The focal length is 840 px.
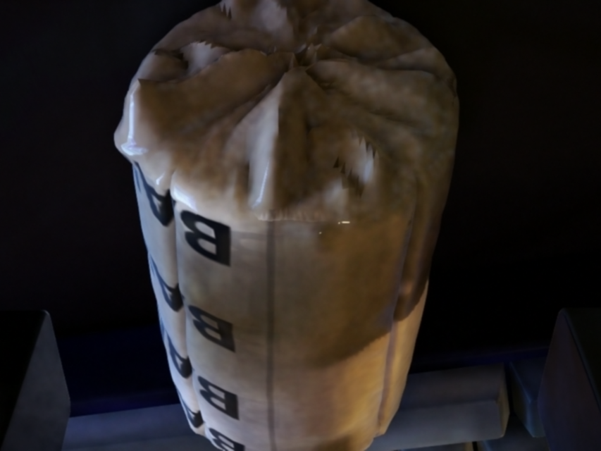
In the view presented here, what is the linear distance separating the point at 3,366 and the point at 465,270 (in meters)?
0.119

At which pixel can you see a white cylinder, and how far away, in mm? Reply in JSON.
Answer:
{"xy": [313, 144], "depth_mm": 111}

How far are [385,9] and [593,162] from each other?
58 millimetres

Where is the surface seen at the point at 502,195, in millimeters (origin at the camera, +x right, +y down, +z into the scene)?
(43, -6, 178)

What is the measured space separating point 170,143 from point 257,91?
1.4cm

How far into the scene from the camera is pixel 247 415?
0.459 ft

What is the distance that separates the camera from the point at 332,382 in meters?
0.133

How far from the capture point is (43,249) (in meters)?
0.190

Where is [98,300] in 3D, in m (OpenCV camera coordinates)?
(-0.049, 0.018, 0.205)

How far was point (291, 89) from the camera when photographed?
112 millimetres

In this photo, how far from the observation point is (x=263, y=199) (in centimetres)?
10.6

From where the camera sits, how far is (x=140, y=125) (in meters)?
0.113

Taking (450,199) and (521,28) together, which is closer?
(521,28)

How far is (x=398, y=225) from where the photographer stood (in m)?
0.112

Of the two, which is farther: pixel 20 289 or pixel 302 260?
pixel 20 289

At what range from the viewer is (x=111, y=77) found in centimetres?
15.3

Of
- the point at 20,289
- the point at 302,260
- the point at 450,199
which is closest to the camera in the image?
the point at 302,260

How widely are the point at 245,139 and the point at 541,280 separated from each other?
0.103 metres
